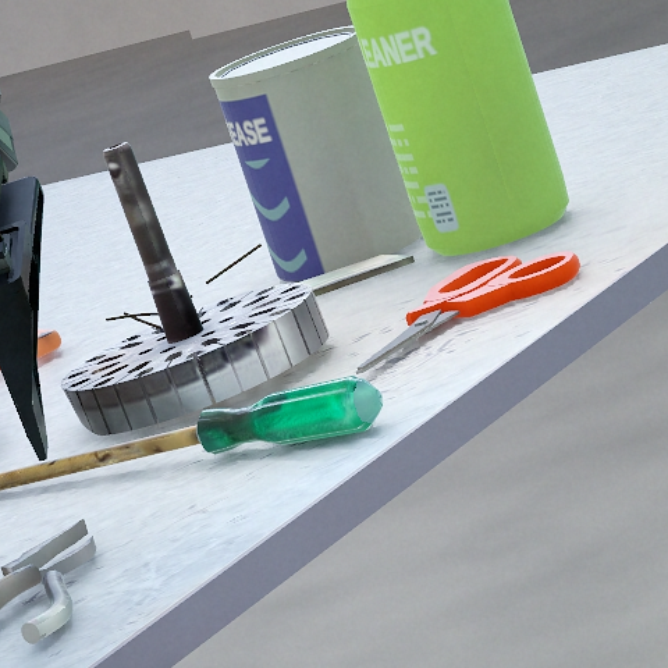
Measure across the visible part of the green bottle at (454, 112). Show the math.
True size ≈ 8.1 cm
Edge pixels: (388, 134), (535, 87)
Apparent size = sqrt((535 - 388)^2 + (134 - 87)^2) = 154 px
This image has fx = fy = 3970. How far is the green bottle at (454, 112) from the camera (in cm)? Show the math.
Distance from the camera = focal length * true size / apparent size = 3970 * 8.1 / 154 = 208.8 cm
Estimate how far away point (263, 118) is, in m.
2.135
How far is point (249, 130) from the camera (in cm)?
214.3
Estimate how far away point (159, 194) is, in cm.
262.8
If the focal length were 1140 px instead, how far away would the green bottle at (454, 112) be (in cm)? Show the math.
Distance from the camera = focal length * true size / apparent size = 1140 * 8.1 / 154 = 60.0 cm
